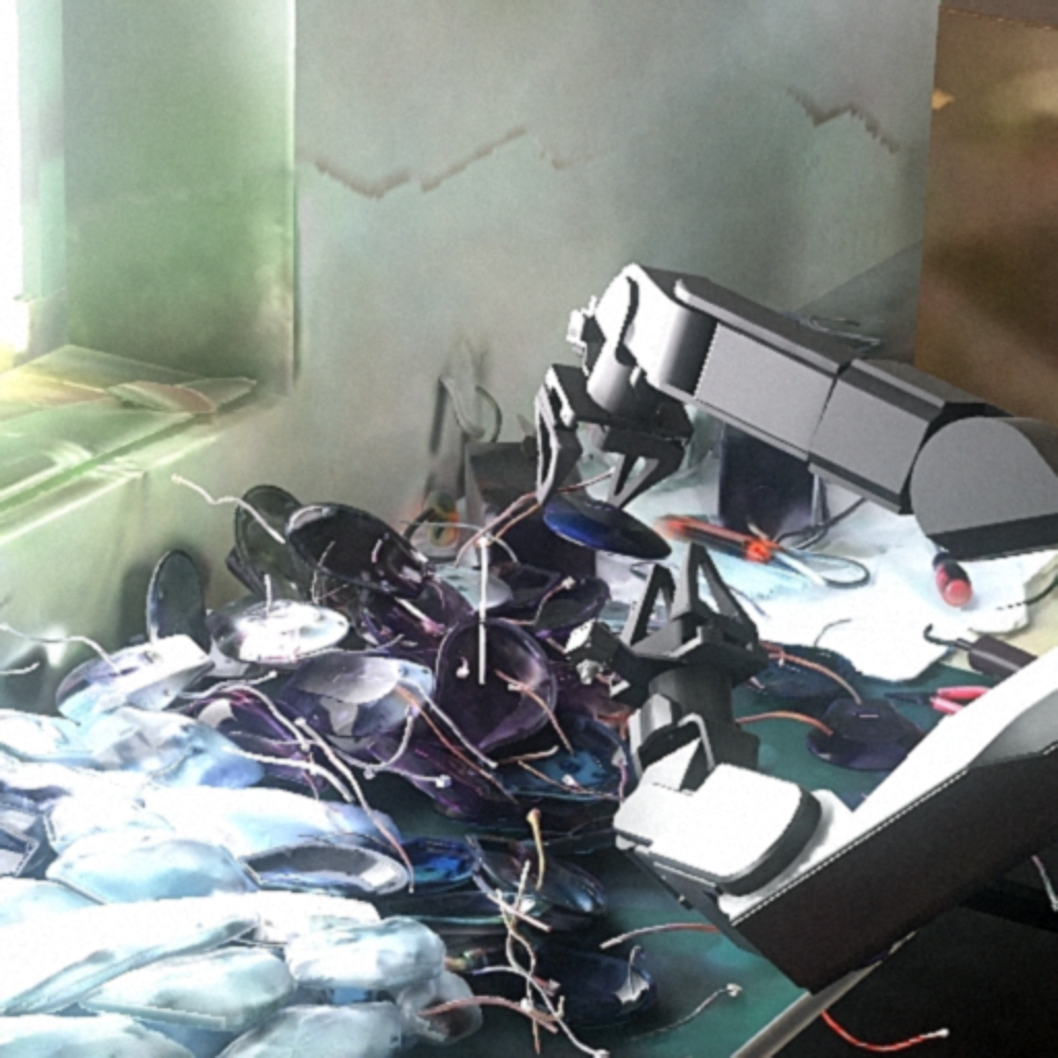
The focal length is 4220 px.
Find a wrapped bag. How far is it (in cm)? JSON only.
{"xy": [19, 891], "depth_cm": 276.6}
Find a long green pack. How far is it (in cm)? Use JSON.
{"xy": [42, 447], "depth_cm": 328.4}
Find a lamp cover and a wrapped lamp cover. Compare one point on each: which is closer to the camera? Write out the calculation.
Lamp cover: pixel (598, 534), depth ~ 306.7 cm
Wrapped lamp cover: pixel (176, 928), depth ~ 271.9 cm
Comparison: 271.9 < 306.7
Closer: wrapped lamp cover
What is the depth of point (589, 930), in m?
2.94
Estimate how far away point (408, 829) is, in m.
3.11
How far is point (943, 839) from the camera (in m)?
2.52
